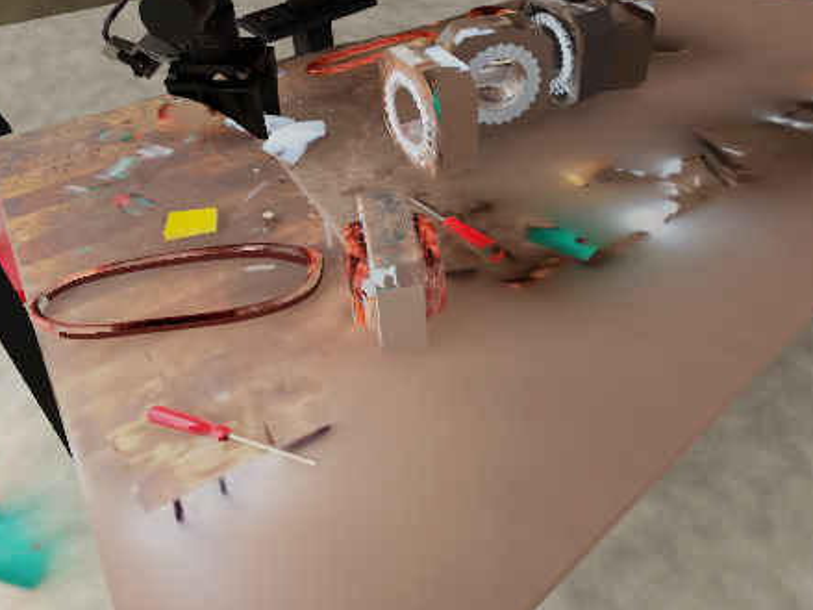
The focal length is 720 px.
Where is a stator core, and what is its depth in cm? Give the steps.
Position in the image: (415, 76)
Edges: (425, 37), (437, 179)
Size in the image = sqrt((437 - 425)^2 + (179 - 37)^2) = 143 px
True size ≈ 16.6 cm
Depth = focal length * true size / size in the image = 720 * 16.6 / 143 = 83.6 cm
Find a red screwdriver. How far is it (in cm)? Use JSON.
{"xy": [465, 238], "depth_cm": 75.6}
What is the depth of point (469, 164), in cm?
85.2
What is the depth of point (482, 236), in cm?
75.0
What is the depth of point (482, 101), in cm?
93.6
